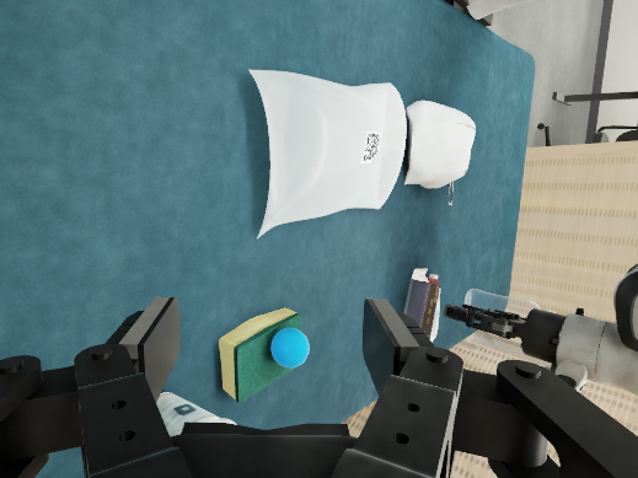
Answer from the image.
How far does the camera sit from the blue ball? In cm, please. 48.9 centimetres.
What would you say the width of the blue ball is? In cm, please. 4.5 centimetres.
